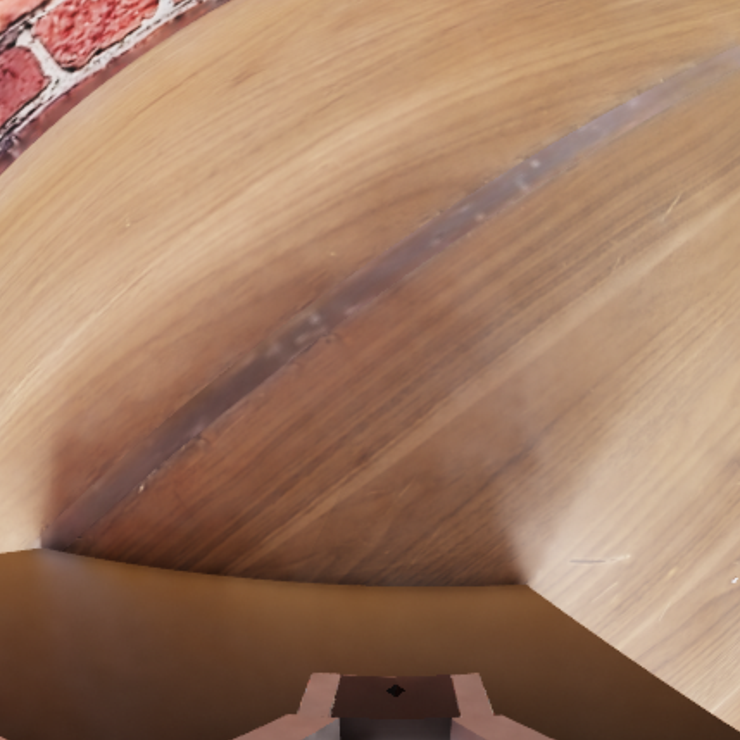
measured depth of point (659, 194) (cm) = 26.3
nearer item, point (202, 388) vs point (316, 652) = point (316, 652)
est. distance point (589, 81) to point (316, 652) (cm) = 36.0
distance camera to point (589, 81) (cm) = 27.5
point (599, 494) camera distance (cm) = 24.4
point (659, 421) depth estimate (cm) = 24.7
